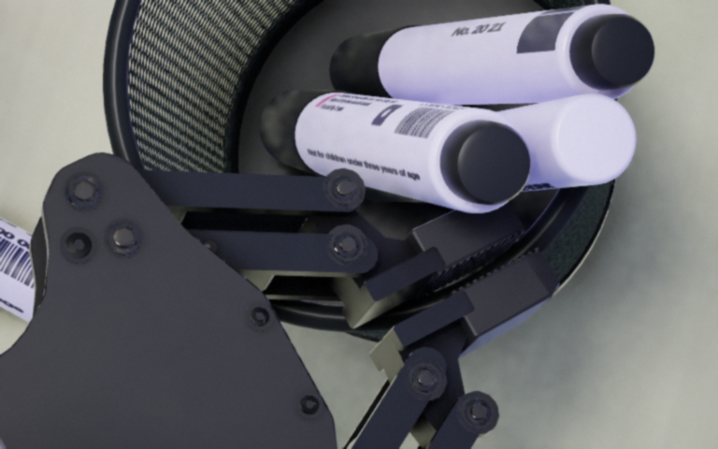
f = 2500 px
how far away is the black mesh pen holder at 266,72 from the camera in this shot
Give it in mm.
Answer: About 545 mm
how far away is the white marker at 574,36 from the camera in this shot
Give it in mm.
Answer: About 403 mm
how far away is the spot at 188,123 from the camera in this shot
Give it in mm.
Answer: About 499 mm
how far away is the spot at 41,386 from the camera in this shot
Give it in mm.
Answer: About 395 mm
